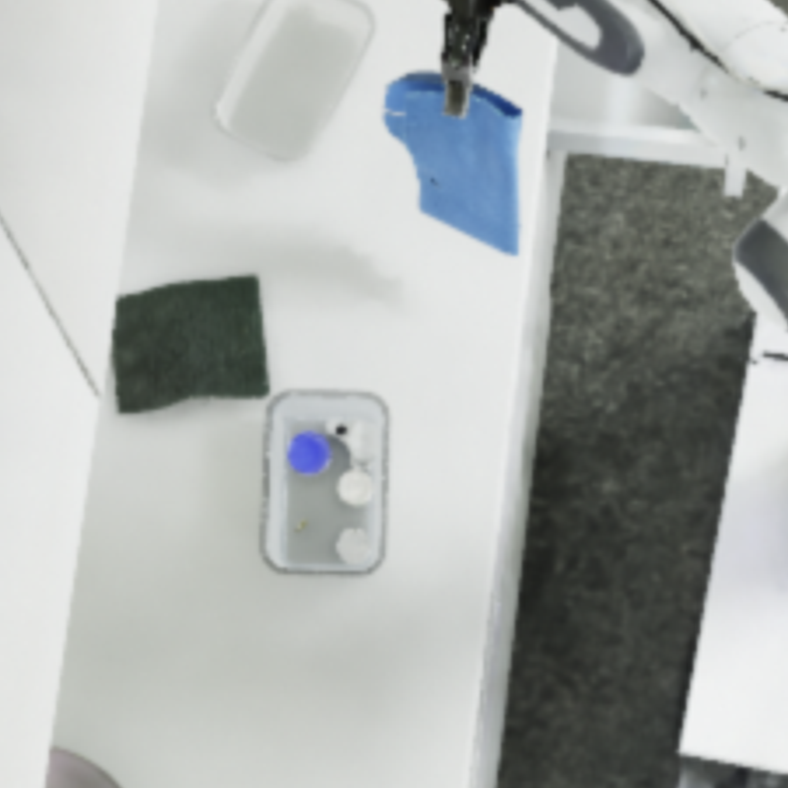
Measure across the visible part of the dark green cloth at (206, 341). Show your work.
Actual size ~ 14.6 cm
Edge pixels: (112, 353), (265, 335)
Size in pixels = sqrt((265 - 112)**2 + (353 - 335)**2) = 154 px
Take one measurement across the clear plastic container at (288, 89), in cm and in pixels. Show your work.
Actual size ~ 11.3 cm
Edge pixels: (241, 42), (346, 94)
Size in pixels = sqrt((346 - 241)**2 + (94 - 42)**2) = 117 px
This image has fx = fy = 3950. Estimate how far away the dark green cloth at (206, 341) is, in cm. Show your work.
Distance = focal length * actual size / size in pixels = 3950 * 14.6 / 154 = 374.5 cm
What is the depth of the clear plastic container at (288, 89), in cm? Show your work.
Distance = focal length * actual size / size in pixels = 3950 * 11.3 / 117 = 381.5 cm
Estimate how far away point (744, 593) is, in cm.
377.8
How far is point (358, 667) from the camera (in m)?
3.64
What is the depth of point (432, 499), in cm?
367.6
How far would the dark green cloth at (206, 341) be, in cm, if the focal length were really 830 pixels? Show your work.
Distance = focal length * actual size / size in pixels = 830 * 14.6 / 154 = 78.7 cm
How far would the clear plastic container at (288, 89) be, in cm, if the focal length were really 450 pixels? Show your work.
Distance = focal length * actual size / size in pixels = 450 * 11.3 / 117 = 43.5 cm
